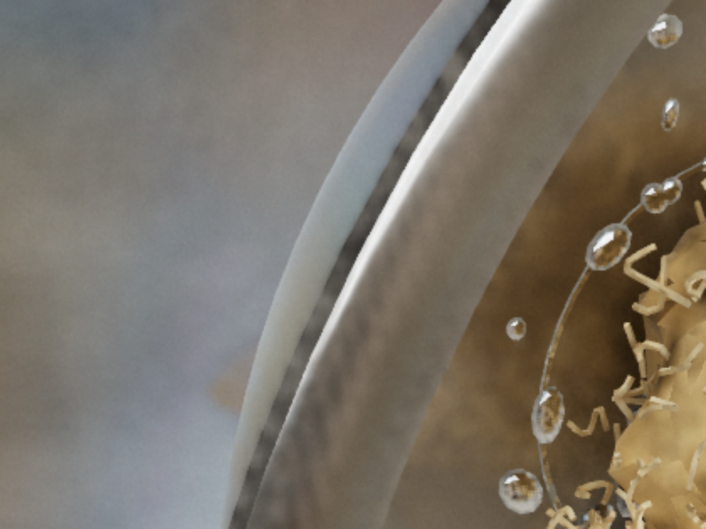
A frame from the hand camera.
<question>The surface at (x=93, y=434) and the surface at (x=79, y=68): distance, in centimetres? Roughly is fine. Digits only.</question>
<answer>8</answer>
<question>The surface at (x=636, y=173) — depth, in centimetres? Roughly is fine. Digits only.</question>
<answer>20</answer>
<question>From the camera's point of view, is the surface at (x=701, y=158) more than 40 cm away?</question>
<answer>No.</answer>
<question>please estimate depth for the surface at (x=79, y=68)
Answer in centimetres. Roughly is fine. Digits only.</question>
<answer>34</answer>
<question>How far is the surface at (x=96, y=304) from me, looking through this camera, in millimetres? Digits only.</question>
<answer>354</answer>
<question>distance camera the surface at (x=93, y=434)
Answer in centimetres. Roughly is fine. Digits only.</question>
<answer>36</answer>
